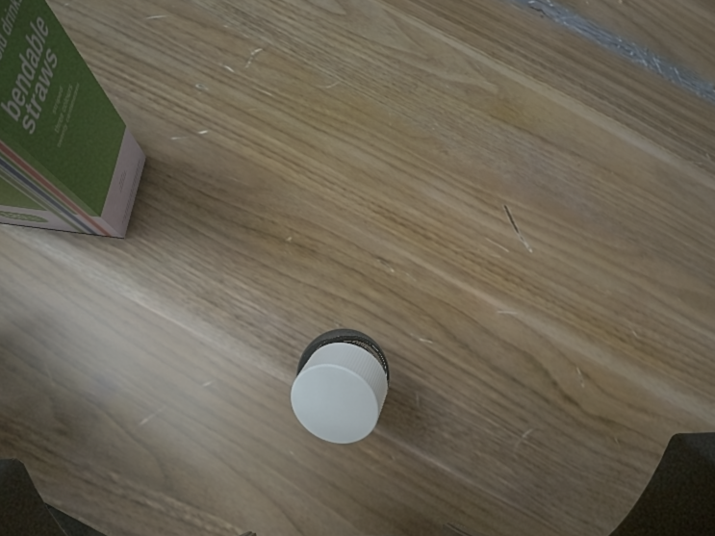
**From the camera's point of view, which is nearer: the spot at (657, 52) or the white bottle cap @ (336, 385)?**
Closer: the white bottle cap @ (336, 385)

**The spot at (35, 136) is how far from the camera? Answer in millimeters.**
173 millimeters, roughly.

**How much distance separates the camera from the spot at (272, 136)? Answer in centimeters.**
Estimated at 30.1 centimeters.

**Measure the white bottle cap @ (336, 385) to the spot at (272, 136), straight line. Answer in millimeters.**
Just about 194 millimeters.

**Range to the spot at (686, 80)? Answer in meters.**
It's 0.368 meters away.

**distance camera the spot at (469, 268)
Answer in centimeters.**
29.6 centimeters, roughly.

